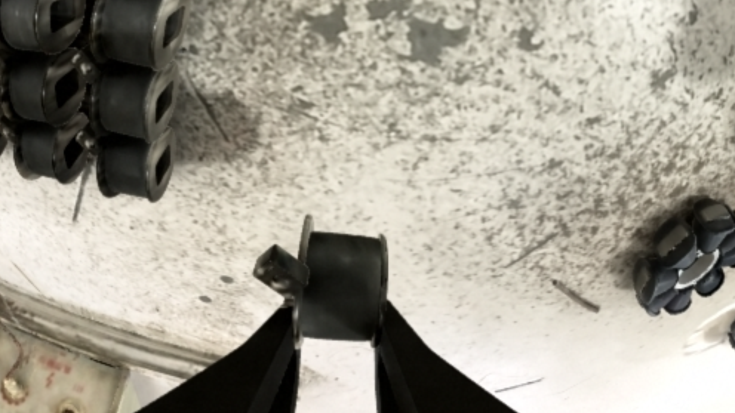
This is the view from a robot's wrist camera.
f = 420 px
### If the hand keeps moving straight where it points, how far until the fingertips are level with the black coil at x=153, y=34, in centimetres? Just the number.
2.2

### side-to-side offset of the black coil at x=153, y=34 from fingertips
Give it in centimetres.
left: 5.2

